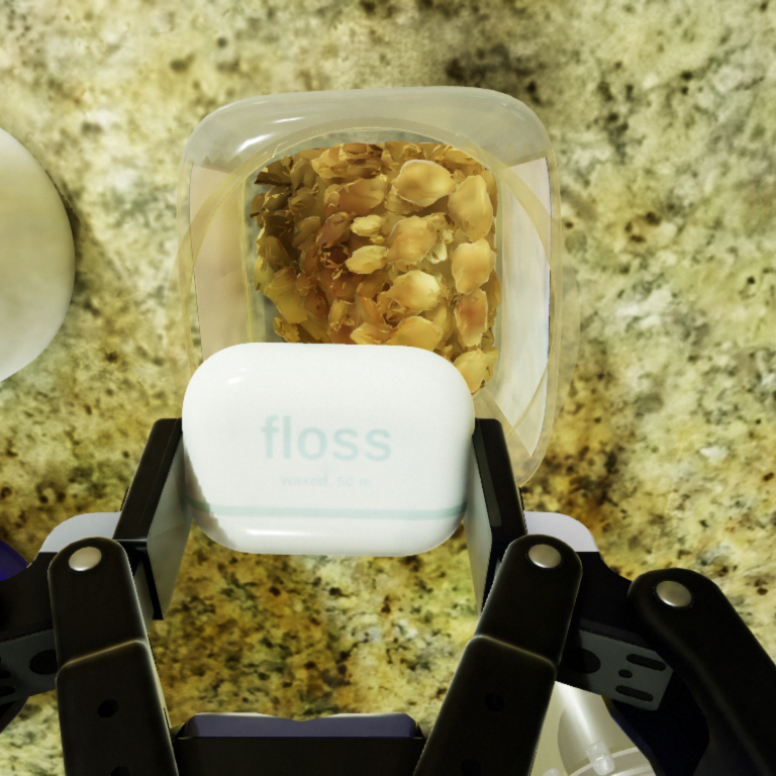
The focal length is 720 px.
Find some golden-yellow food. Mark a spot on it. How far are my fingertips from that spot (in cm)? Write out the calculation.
Where the fingertips would meet: pixel (329, 436), depth ≈ 16.1 cm
Golden-yellow food: pixel (413, 284), depth ≈ 29.6 cm
Ahead = object depth - fingertip depth = 29.6 - 16.1 = 13.5 cm
Right of the fingertips ≈ 2.9 cm
Down from the fingertips ≈ -5.4 cm
Straight-line distance = √(ahead² + right² + down²) = √(13.5² + 2.9² + (-5.4)²) = 14.8 cm
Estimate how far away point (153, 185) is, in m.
0.339
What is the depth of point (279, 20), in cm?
32.0
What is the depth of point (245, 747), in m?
0.091
